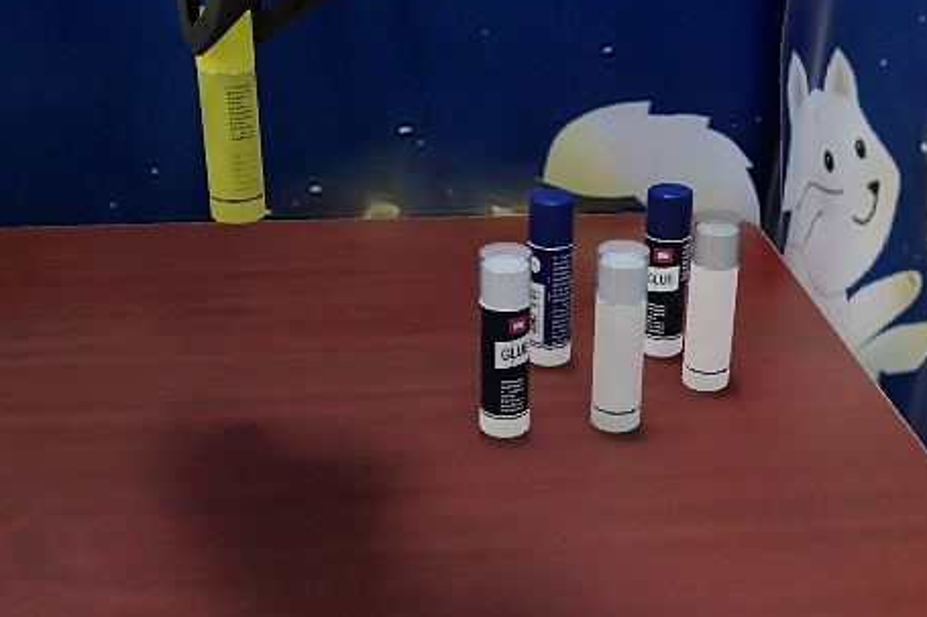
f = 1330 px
Not the length, the width: how wide is the yellow glue stick at [225, 106] in m?
0.024 meters.
Compute the real length of the yellow glue stick at [225, 106]. Use m.
0.069 meters.
Which is farther from the spot the photo was taken from, the yellow glue stick at [225, 106] or the capped white glue stick at [710, 314]?
The capped white glue stick.
